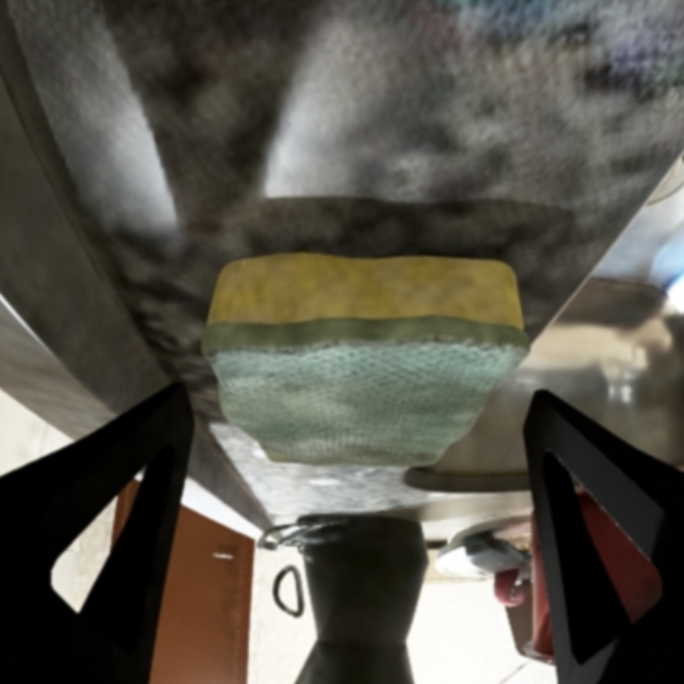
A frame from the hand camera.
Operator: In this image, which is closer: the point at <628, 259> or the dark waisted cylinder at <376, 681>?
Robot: the point at <628, 259>
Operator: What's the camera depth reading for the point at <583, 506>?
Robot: 39.0cm
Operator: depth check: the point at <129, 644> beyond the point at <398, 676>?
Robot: no
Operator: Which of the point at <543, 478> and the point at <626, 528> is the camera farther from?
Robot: the point at <543, 478>
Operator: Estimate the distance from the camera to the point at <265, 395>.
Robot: 10.5cm
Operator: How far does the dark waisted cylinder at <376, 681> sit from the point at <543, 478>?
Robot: 51.4cm
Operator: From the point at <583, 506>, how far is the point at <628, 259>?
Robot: 22.9cm
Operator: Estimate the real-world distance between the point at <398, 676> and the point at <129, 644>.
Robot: 53.2cm
